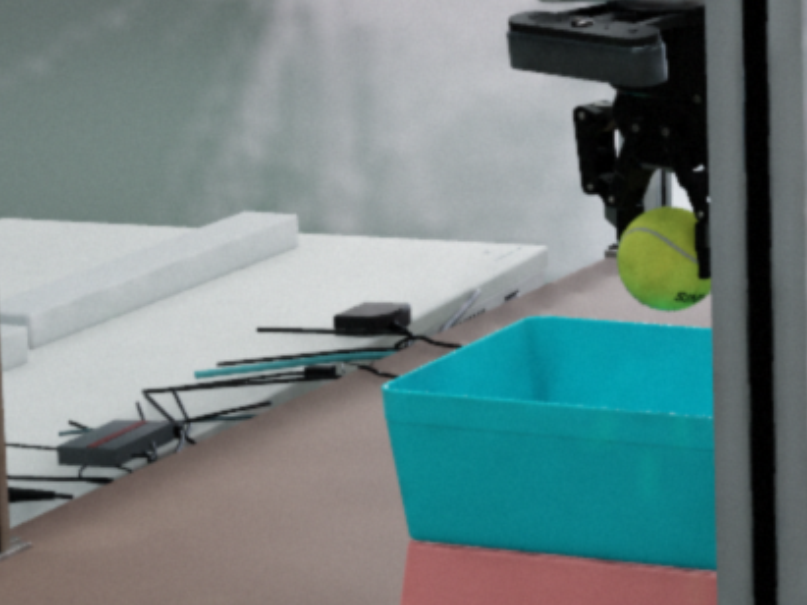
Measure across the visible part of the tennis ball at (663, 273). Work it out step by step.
Actual span: about 6.6 cm
Opposite edges: (651, 210), (671, 309)
Apparent span = sqrt((671 - 651)^2 + (309 - 210)^2) = 101 px
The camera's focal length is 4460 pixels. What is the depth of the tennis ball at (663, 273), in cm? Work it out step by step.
Depth = focal length * actual span / apparent span = 4460 * 6.6 / 101 = 291.4 cm
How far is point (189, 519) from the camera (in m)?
3.425
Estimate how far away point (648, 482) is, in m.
2.839
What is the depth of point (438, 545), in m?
2.924
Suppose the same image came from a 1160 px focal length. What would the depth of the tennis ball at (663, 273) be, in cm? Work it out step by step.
Depth = focal length * actual span / apparent span = 1160 * 6.6 / 101 = 75.8 cm
